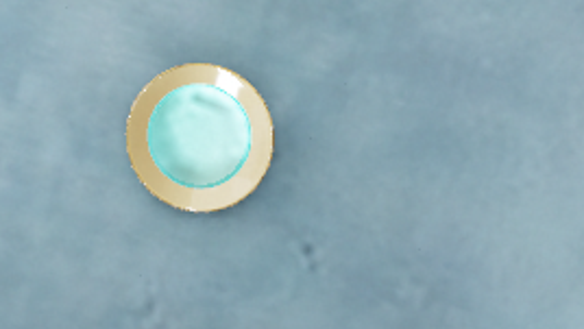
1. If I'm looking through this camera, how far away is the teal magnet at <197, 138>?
18.7 centimeters.
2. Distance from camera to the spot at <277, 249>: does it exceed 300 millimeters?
No.
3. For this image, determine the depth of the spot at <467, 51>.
19.7 centimeters.
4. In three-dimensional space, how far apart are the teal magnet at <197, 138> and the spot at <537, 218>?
7.4 centimeters.
